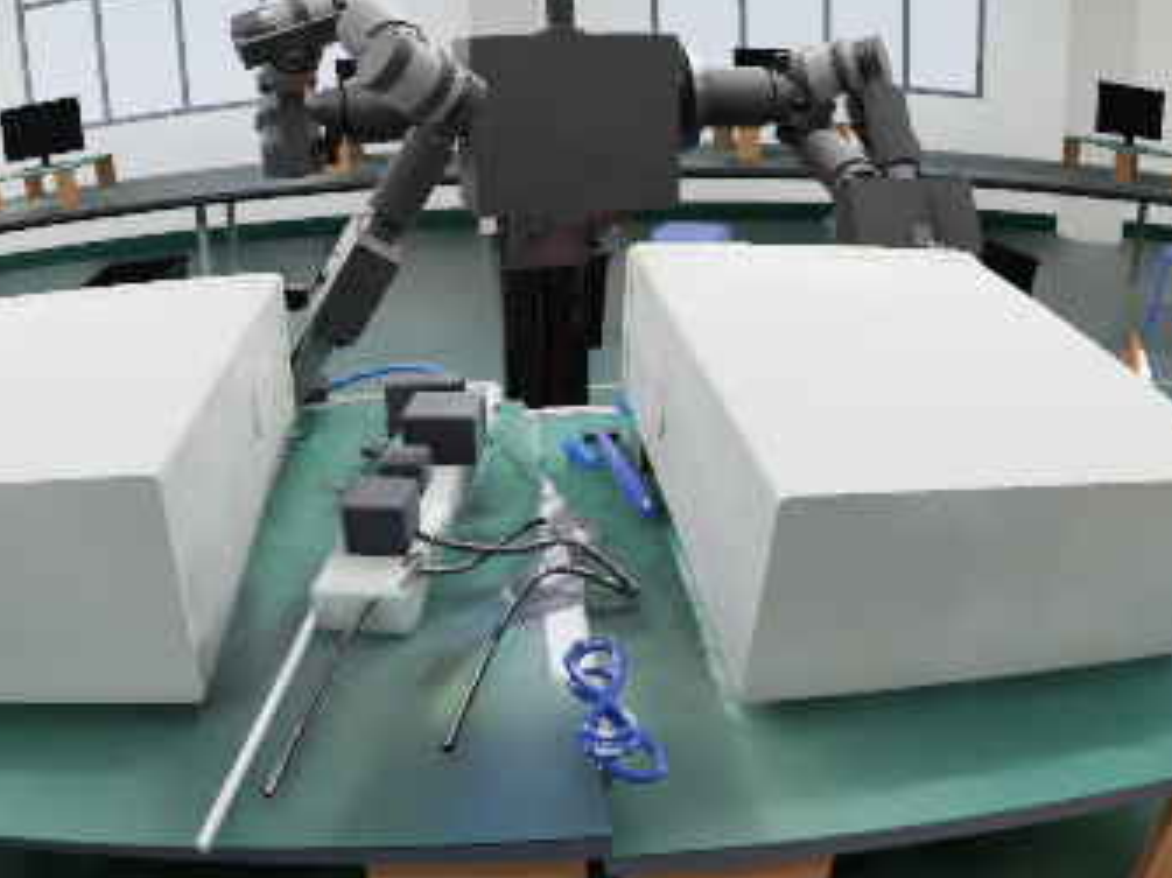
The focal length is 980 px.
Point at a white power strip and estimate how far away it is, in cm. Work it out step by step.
Position in the image: (407, 596)
Edges: (315, 581), (430, 590)
Span in the image = sqrt((430 - 315)^2 + (590 - 581)^2) = 115 px
Real span: about 7.3 cm
Distance from the camera = focal length * real span / span in the image = 980 * 7.3 / 115 = 62.2 cm
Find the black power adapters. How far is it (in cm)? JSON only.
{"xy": [390, 515], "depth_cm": 58.7}
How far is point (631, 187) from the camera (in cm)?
128.0
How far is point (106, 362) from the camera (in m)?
0.607
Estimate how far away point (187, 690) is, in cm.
50.9
